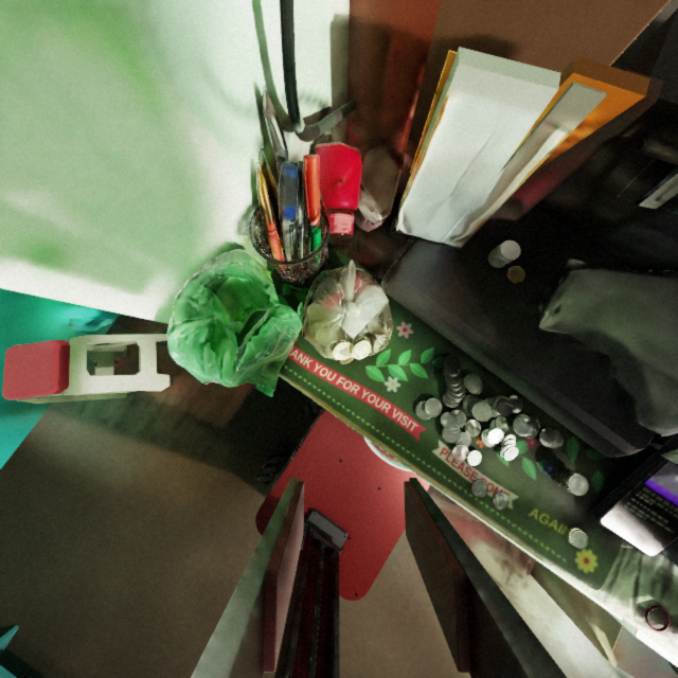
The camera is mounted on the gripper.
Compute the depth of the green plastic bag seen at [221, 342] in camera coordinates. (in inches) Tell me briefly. Around 7.3in.
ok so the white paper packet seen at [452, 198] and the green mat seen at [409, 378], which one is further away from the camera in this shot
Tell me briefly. The green mat.
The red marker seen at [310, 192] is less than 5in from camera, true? No.
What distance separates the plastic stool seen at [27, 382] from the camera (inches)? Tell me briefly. The camera is 29.1in from the plastic stool seen at [27, 382].
